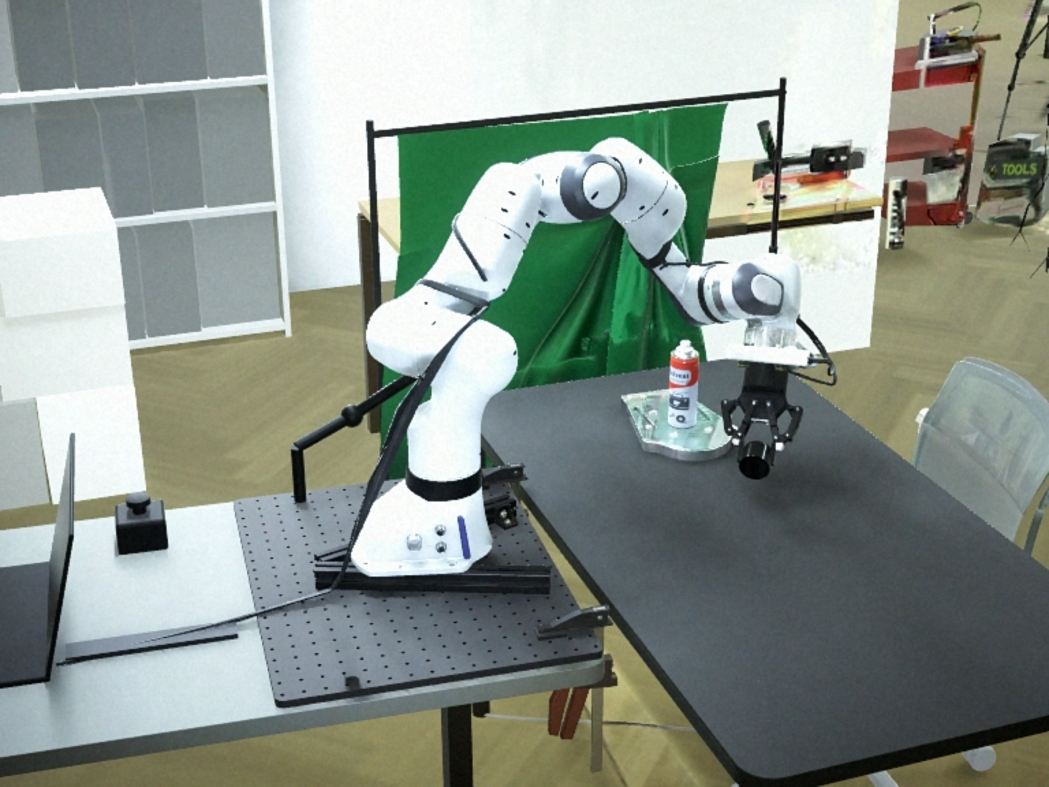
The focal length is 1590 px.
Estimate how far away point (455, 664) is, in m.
2.240
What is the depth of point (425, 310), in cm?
234.3
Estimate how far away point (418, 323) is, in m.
2.332
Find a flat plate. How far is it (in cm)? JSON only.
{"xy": [642, 420], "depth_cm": 299.1}
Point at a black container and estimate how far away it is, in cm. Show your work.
Location: (760, 450)
Opposite edges: (754, 439), (754, 479)
Span in pixels = 479 - 439 = 40 px
True span: about 6.8 cm
Depth = focal length * true span / span in pixels = 1590 * 6.8 / 40 = 270.3 cm
